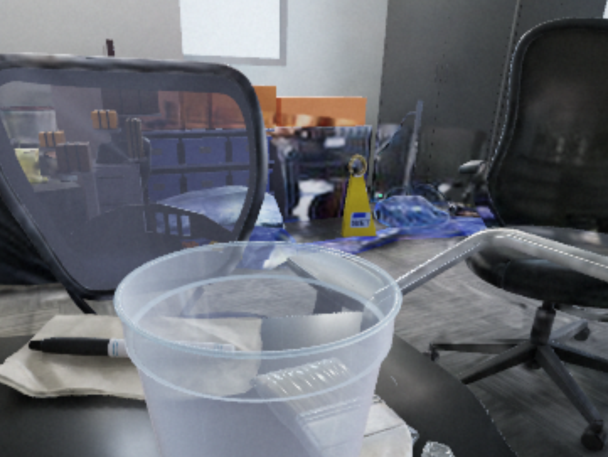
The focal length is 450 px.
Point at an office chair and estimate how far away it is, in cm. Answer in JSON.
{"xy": [48, 135], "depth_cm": 81.3}
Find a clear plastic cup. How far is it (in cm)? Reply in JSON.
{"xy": [204, 343], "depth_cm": 19.5}
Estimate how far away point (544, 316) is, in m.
1.40
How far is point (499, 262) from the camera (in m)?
1.19
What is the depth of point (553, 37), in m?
1.39
